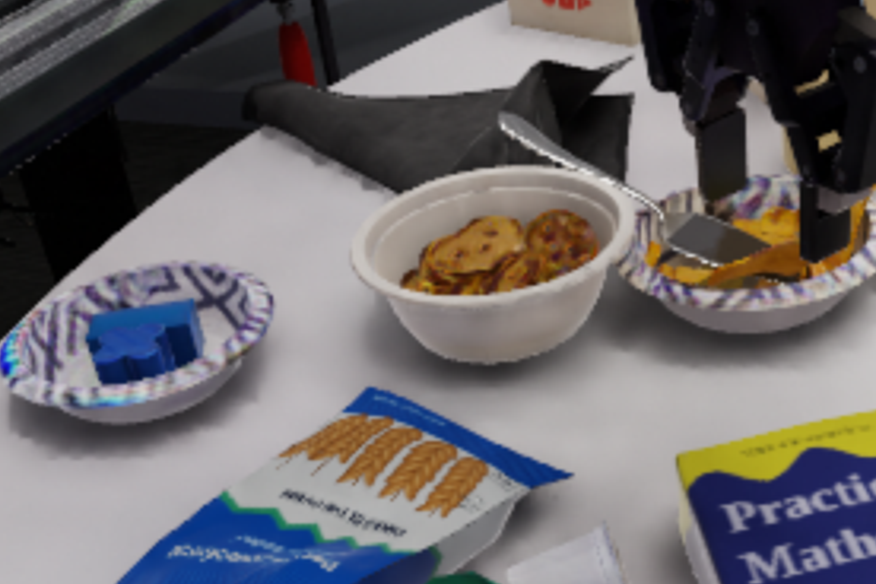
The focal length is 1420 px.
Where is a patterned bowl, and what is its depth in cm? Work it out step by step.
Position in the image: (49, 360)
Opposite edges: (0, 379), (272, 311)
Apparent size = √((272 − 0)² + (379 − 311)²) = 280 px
Actual size ≈ 14.9 cm
Depth = focal length × actual size / apparent size = 1420 × 14.9 / 280 = 75.6 cm
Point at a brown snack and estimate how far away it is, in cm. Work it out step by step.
Position in the image: (468, 265)
Opposite edges: (432, 264), (523, 228)
Apparent size = √((523 − 432)² + (264 − 228)²) = 98 px
Actual size ≈ 5.8 cm
Depth = focal length × actual size / apparent size = 1420 × 5.8 / 98 = 84.0 cm
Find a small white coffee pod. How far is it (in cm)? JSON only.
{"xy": [557, 582], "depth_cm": 55.9}
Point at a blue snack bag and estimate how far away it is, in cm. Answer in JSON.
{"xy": [379, 544], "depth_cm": 60.4}
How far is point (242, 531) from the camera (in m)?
0.636
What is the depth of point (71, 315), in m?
0.828
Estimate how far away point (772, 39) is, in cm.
50.4
